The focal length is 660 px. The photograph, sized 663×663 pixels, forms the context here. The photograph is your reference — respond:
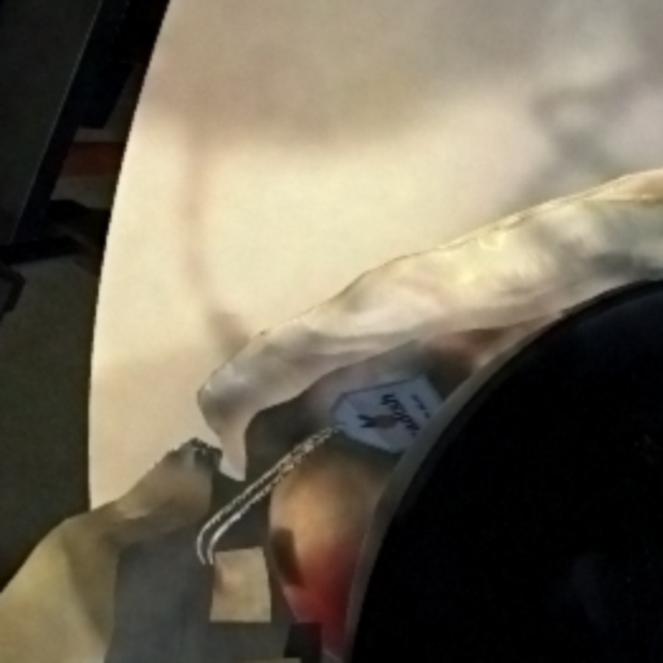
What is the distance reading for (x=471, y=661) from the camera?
19.2 cm

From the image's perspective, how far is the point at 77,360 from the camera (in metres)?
1.266

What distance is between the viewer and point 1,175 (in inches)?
11.94

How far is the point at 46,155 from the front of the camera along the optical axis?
29.4 centimetres

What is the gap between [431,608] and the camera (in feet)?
0.620

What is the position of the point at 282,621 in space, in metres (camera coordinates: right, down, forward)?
(-0.020, 0.113, 0.265)

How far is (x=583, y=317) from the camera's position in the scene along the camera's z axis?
13.0 cm

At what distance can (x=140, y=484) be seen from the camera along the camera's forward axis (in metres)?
0.194

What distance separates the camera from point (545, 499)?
0.197m

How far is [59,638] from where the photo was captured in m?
0.158

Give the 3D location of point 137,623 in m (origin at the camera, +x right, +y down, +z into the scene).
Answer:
(-0.063, 0.094, 0.217)

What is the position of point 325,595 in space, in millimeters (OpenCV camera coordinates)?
(-2, 72, 186)
